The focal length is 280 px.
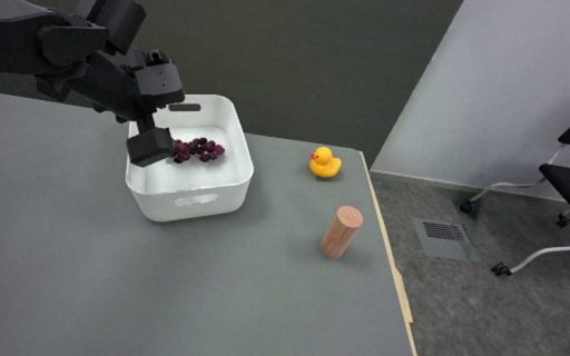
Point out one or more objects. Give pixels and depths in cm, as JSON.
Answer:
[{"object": "dark purple grapes", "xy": [190, 149], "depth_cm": 59.5}, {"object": "yellow rubber duck", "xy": [330, 165], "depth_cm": 65.3}, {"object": "reddish brown wooden cylinder", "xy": [344, 216], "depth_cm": 46.1}]

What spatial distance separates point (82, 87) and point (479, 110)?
1786mm

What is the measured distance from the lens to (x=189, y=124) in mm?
689

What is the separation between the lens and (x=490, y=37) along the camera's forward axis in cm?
127.0

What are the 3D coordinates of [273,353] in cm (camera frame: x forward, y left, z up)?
(39.9, 1.7, -24.8)

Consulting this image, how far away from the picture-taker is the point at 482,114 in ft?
5.083

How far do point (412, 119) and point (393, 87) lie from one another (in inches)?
12.77

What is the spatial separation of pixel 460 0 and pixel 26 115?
4.737 feet

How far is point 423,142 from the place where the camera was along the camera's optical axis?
169.9cm

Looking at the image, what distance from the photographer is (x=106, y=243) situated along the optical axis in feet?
1.524

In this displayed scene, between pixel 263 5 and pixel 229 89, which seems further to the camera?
pixel 229 89

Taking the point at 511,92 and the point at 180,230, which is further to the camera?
the point at 511,92

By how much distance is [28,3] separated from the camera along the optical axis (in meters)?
0.261

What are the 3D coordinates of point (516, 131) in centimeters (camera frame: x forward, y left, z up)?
(162.7, -133.0, 26.6)

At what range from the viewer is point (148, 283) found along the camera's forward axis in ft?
1.422

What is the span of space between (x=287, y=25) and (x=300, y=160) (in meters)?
0.754

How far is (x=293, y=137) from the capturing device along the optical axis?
1.576 metres

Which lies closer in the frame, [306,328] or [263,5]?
[306,328]
